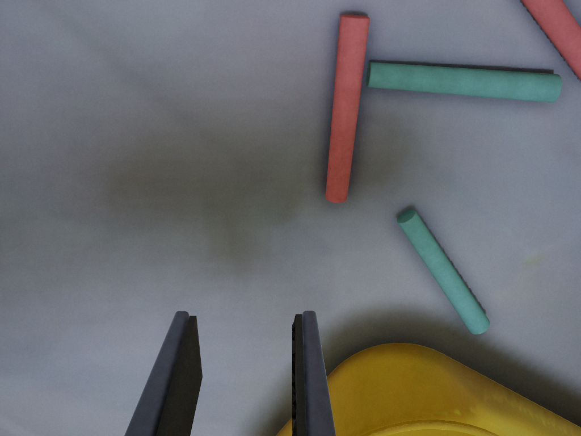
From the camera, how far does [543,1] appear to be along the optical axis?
7.14 inches

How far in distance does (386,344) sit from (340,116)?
0.120m

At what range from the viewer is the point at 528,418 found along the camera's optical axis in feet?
0.813

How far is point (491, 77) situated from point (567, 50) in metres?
0.028

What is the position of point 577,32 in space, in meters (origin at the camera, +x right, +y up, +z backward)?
(0.104, 0.067, -0.187)

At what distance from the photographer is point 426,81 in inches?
7.64

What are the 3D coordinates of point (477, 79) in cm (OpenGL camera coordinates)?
(7.0, 5.2, -19.4)

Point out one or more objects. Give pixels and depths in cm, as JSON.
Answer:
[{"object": "red chalk stick", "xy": [346, 118], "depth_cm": 20.0}, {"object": "green chalk stick", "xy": [468, 83], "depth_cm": 19.4}]

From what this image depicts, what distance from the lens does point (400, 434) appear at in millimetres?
289

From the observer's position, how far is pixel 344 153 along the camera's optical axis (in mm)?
206

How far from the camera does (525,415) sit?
25.0cm

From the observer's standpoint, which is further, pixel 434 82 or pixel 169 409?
pixel 434 82

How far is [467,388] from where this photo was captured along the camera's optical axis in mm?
236

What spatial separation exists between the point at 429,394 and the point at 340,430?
4.1 centimetres

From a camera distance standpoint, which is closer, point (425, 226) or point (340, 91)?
point (340, 91)

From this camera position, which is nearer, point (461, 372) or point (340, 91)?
point (340, 91)

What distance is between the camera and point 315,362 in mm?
134
